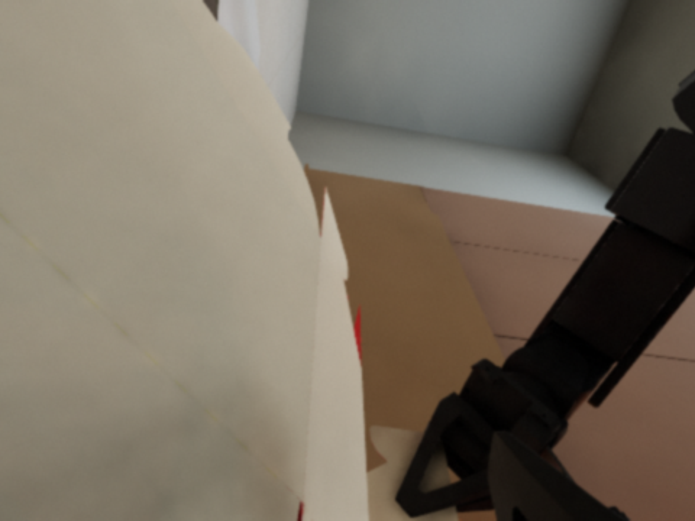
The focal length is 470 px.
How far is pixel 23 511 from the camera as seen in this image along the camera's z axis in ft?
0.15

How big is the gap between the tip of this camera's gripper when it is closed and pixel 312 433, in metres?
0.01

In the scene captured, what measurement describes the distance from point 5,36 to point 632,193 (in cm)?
42.5

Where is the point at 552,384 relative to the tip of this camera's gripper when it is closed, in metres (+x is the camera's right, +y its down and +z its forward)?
(0.158, 0.050, 0.253)

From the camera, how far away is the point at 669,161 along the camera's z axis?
0.37 m

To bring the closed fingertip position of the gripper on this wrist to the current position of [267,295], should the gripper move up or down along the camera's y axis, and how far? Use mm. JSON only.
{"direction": "up", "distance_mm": 35}

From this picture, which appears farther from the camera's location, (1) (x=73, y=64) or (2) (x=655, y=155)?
(2) (x=655, y=155)

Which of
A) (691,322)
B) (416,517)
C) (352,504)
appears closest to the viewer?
(352,504)

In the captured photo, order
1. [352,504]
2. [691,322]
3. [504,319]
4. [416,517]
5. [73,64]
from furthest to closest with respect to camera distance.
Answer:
[691,322]
[504,319]
[416,517]
[352,504]
[73,64]

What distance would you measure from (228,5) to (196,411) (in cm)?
69.0

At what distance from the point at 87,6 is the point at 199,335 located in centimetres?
7.1

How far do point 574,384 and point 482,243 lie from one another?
108.8 cm

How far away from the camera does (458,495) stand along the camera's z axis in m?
0.29

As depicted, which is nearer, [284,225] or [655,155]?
[284,225]

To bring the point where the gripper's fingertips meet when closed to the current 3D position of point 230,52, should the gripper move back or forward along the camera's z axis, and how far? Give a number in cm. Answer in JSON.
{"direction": "forward", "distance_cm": 6.5}

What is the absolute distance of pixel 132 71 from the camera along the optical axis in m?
0.10

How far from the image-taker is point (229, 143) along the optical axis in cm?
13.6

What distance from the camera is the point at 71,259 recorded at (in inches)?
2.60

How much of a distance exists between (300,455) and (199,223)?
2.19 inches

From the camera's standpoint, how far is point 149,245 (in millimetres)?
84

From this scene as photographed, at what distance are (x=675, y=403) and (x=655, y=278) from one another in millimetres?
725

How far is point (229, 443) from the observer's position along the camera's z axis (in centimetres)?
8.3

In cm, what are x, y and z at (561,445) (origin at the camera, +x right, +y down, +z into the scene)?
(35.1, 30.4, 78.1)

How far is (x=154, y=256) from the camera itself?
0.08 metres

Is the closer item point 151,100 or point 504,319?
point 151,100

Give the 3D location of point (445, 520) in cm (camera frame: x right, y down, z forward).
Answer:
(5.9, 15.8, 28.6)

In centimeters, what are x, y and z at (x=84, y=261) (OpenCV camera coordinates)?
(-3.9, 0.0, 6.8)
